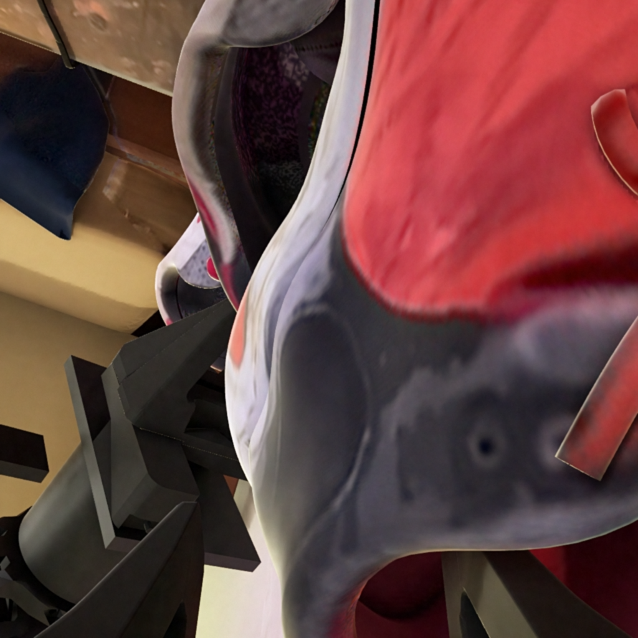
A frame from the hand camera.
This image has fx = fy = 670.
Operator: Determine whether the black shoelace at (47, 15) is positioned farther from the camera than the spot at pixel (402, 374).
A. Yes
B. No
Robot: A
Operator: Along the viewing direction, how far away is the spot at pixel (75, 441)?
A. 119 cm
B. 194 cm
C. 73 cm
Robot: A
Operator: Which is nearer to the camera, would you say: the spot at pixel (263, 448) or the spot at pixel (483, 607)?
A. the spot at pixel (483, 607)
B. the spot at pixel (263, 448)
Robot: A
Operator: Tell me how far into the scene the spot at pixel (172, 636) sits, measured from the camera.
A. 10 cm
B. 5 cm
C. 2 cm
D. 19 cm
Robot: A
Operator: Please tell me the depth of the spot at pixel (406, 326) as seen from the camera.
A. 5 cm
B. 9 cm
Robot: B
